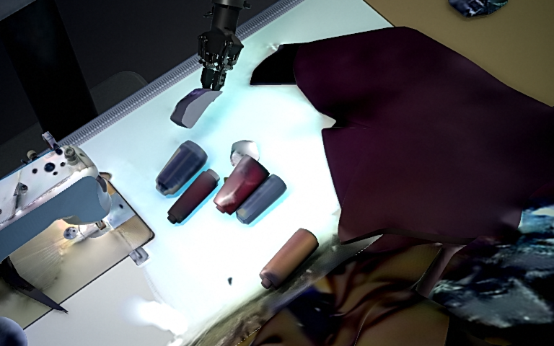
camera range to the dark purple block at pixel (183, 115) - 1.92 m
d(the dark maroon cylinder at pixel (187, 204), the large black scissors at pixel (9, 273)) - 0.35 m
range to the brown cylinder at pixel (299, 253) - 1.83 m
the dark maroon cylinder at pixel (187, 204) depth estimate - 1.91 m
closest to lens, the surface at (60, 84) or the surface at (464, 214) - The surface at (464, 214)
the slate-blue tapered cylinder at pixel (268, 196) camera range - 1.91 m
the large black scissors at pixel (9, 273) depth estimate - 1.89 m
